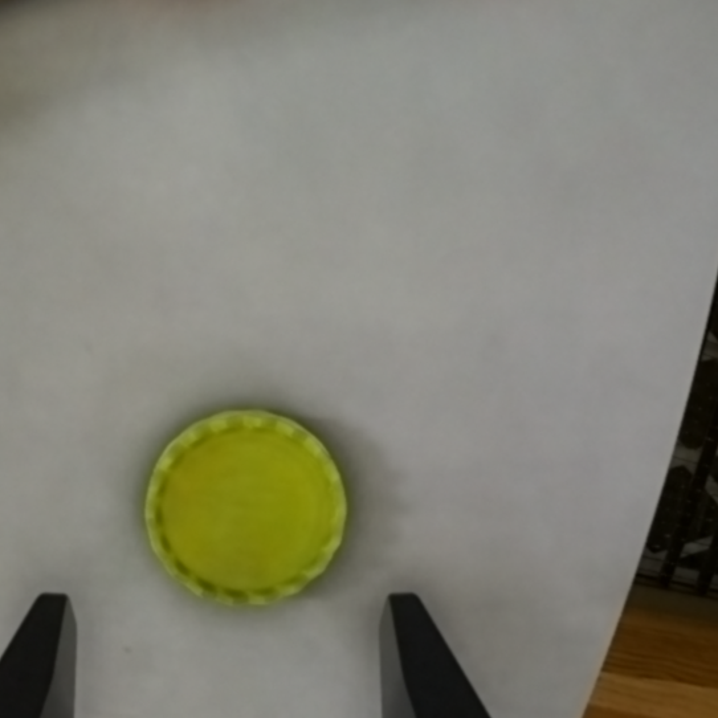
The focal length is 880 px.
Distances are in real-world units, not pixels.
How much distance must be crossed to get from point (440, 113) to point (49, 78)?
62mm

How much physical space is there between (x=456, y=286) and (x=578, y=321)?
0.022 metres

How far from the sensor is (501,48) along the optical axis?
0.452 ft

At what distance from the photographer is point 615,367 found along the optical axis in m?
0.149

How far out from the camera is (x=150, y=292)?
5.31 inches

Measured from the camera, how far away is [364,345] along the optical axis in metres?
0.141

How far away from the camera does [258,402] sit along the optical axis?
14.0cm

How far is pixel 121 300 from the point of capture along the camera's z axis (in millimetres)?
134

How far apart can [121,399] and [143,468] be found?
1.2cm

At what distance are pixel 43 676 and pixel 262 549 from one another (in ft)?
0.155

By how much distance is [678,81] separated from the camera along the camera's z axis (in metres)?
0.143

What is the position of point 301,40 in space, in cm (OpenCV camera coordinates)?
(-0.8, -5.0, 13.3)

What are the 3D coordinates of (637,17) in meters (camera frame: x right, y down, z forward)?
(0.050, -0.059, 0.141)

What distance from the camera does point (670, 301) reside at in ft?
0.488

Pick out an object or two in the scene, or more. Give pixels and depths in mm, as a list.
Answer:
- yellow chip [231, 481]: 136 mm
